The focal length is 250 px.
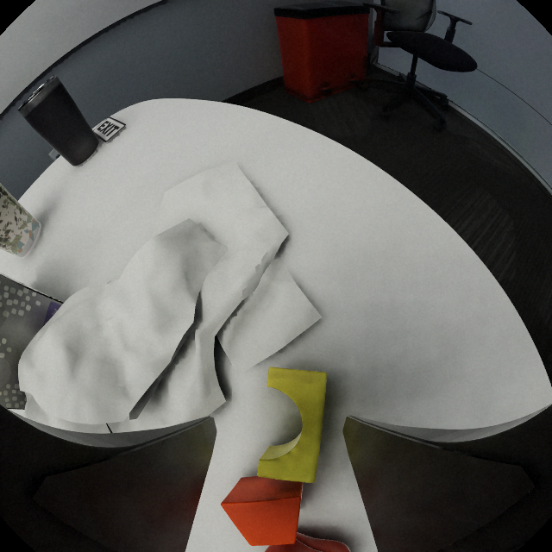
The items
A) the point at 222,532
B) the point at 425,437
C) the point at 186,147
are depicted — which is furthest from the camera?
the point at 186,147

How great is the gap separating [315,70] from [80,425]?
1.684 m

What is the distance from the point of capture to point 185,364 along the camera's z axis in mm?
142

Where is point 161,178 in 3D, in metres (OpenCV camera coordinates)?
(-0.117, -0.101, 0.228)

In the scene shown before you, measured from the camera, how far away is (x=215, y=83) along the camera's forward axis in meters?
1.193

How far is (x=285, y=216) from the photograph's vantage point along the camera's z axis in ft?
0.620

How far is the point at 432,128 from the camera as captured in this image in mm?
1146

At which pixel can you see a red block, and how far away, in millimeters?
(254, 506), 86 millimeters

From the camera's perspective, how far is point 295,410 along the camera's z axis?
13.8cm

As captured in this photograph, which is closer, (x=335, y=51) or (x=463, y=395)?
(x=463, y=395)

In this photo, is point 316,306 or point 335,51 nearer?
point 316,306

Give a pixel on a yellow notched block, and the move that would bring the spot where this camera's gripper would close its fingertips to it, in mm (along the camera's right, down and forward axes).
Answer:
[312, 394], offset (16, -8, 15)

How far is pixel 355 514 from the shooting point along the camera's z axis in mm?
105

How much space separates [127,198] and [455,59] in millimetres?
1492

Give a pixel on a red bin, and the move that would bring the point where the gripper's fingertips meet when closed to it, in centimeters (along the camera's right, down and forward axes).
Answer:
(332,30), offset (31.5, -144.3, 81.3)

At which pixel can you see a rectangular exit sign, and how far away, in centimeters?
[111,130], 29.4 centimeters

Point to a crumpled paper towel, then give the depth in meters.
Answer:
[78, 379], 0.107 meters

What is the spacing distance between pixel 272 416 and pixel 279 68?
75.31 inches

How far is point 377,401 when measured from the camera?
0.133m

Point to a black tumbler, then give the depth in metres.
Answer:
[47,111], 0.178 metres

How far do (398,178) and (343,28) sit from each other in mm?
995

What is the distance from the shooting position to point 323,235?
179mm

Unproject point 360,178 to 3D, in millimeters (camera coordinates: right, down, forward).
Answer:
(71, -83, 195)
